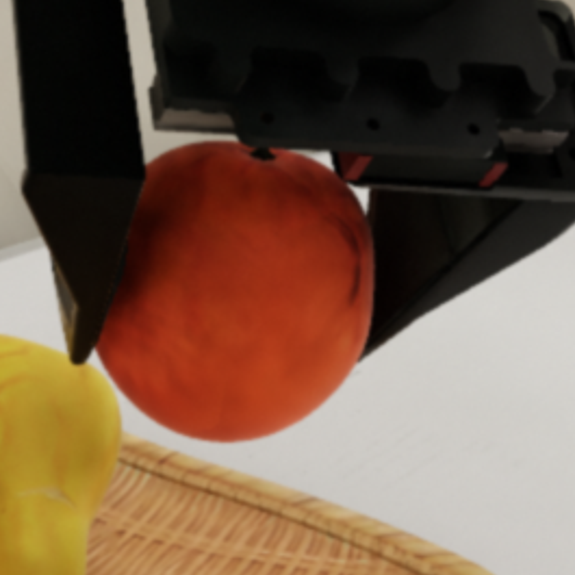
Query: Estimate the camera's range to the tan wicker bowl seen at column 198, row 558.
Result: I'd say 36.3 centimetres.
Query: In terms of distance from the camera, does the spot at column 393, row 311 exceed the spot at column 298, row 450?
Result: No.
Query: Along the camera's depth axis, how much farther is the spot at column 44, row 461 than the spot at column 79, row 222?
Result: It's 8.5 centimetres deeper.
Query: what depth is the spot at column 222, row 29 at
Result: It's 21.2 centimetres away.
Query: Does the spot at column 244, row 543 lie farther from the camera than the spot at column 320, row 361?
Result: Yes.
